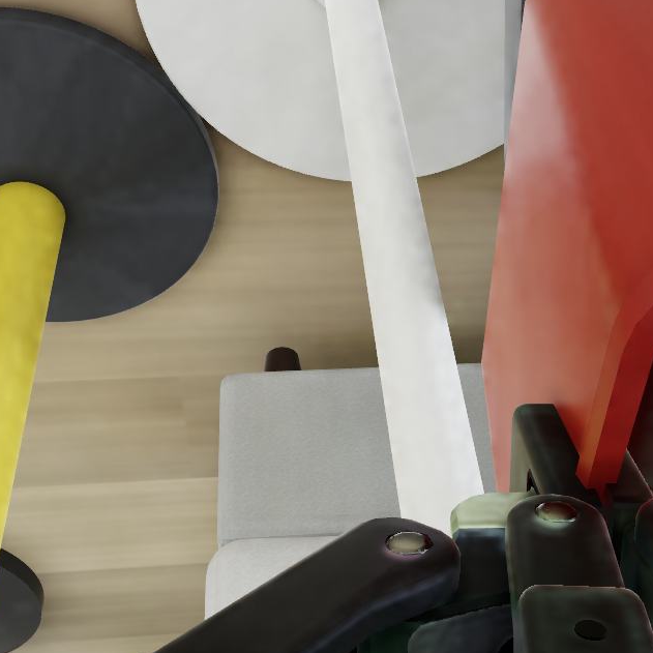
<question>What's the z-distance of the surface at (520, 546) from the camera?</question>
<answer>4.4 in</answer>
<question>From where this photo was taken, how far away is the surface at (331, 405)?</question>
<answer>38.1 in</answer>
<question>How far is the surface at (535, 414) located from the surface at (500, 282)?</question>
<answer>2.6 in</answer>
